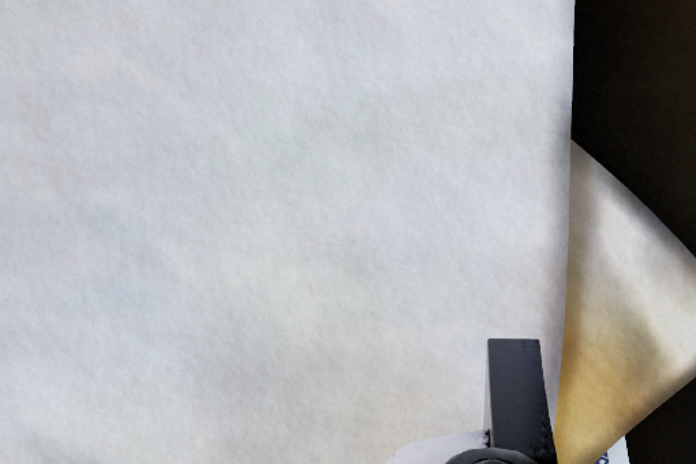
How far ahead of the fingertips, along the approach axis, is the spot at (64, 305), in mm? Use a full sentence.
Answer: Along the tool axis, the spot at (64, 305) sits beyond the tool tip by 71 millimeters.
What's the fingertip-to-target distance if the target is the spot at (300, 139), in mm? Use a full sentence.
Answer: The Euclidean distance from the gripper fingertips to the spot at (300, 139) is 95 millimeters.
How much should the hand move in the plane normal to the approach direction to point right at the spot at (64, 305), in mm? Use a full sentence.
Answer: Aligning the claw with the spot at (64, 305) in gripper coordinates takes 107 millimeters to the left and 11 millimeters down.
